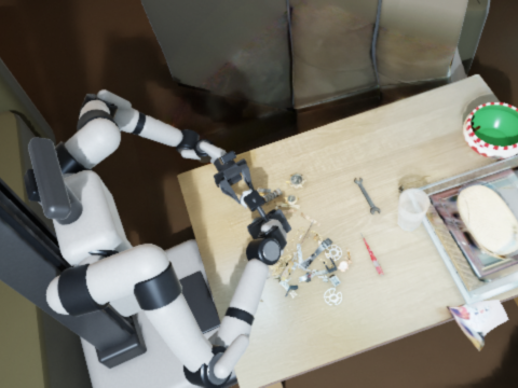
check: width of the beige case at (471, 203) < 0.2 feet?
No
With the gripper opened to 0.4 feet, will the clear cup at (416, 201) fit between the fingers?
Yes
